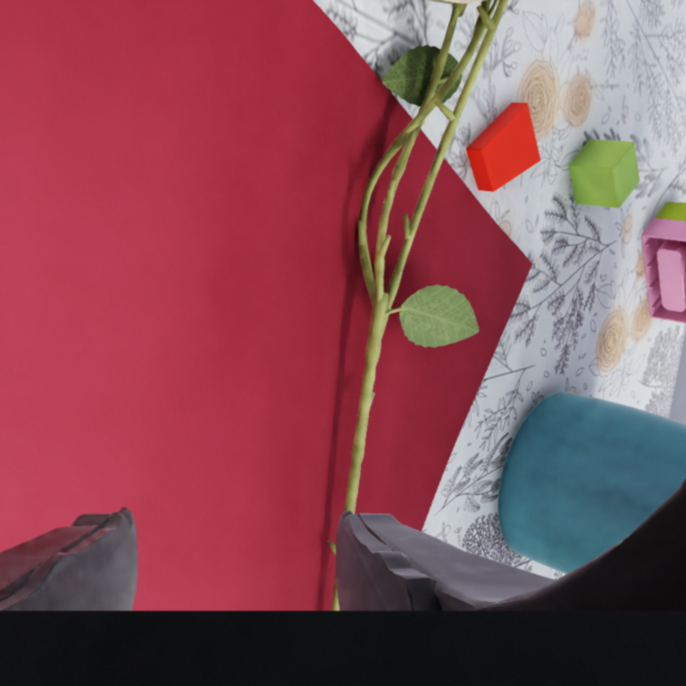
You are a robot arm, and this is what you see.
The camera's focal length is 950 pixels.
Is the light green cube's width under 76 mm? Return JSON. Answer: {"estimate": true}
How far does the light green cube located at 606,162 sit from the white flowers located at 450,315? Use mm. Return JSON. Answer: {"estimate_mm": 156}
What is the depth value of the white flowers? Use mm. Return JSON. Answer: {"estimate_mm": 396}
From this vantage point, how far off is the light green cube? Use mm. Return JSON. Answer: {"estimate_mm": 486}
